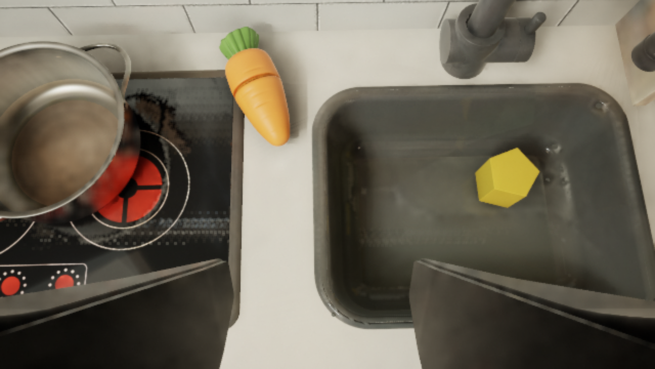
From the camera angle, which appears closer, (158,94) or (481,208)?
(158,94)

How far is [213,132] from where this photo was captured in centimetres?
36.7

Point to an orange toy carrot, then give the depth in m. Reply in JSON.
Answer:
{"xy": [270, 113], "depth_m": 0.342}

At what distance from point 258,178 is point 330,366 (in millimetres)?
141

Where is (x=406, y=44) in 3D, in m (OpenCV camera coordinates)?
(0.064, -0.112, 0.392)

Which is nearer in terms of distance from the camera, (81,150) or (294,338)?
(294,338)

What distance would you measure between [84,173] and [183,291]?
32.7cm

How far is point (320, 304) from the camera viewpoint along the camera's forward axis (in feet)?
1.106

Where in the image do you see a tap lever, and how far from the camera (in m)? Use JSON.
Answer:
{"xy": [526, 51], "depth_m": 0.353}

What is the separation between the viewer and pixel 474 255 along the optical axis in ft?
1.339

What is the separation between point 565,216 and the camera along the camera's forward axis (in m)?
0.411

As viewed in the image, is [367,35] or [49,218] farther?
[367,35]

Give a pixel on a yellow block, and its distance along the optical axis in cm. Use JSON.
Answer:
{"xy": [500, 177], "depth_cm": 38.2}

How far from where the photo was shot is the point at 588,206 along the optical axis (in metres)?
0.390

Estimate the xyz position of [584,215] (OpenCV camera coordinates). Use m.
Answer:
(0.208, 0.025, 0.394)

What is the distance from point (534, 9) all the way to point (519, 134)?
104mm

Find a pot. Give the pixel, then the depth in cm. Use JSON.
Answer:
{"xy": [76, 135], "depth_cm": 36.5}

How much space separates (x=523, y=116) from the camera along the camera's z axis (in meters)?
0.401

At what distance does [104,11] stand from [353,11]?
0.186 metres

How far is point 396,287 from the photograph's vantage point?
40.1 cm

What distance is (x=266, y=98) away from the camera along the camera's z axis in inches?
13.46

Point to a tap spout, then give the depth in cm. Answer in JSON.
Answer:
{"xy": [491, 10], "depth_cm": 31.1}
